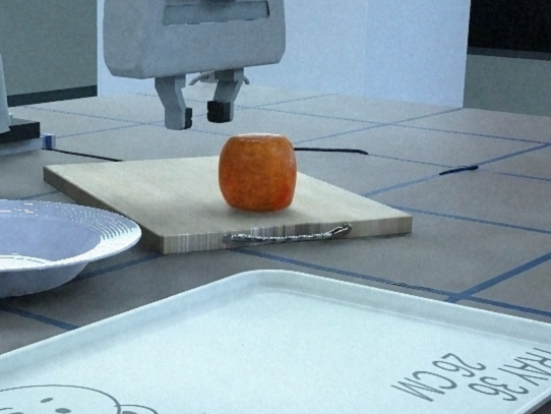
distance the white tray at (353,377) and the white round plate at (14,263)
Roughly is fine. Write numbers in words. thirty-three centimetres
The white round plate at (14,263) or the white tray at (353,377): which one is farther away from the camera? the white round plate
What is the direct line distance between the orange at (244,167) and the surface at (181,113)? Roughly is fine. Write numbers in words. eight centimetres
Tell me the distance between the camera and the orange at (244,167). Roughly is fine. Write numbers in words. one hundred seven centimetres
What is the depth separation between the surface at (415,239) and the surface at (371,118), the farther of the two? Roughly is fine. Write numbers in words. seventy-two centimetres
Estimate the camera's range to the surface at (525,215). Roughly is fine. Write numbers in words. one hundred twenty-one centimetres
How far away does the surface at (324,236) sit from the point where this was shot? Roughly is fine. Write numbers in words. one hundred five centimetres
